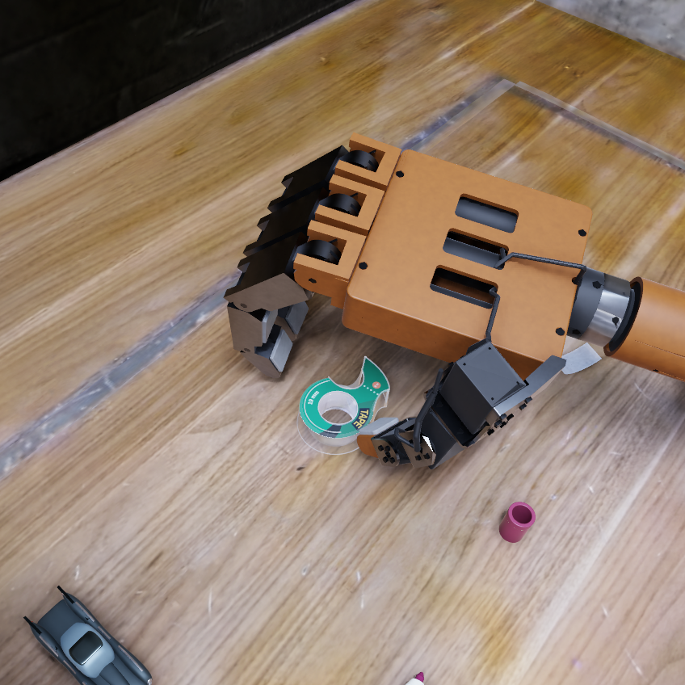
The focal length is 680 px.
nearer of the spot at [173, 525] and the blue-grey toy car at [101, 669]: blue-grey toy car at [101, 669]
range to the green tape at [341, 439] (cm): 49.0
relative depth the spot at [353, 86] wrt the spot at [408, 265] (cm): 43.0
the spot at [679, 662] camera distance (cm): 42.8
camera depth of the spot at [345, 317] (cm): 40.0
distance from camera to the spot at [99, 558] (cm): 44.5
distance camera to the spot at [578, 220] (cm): 41.7
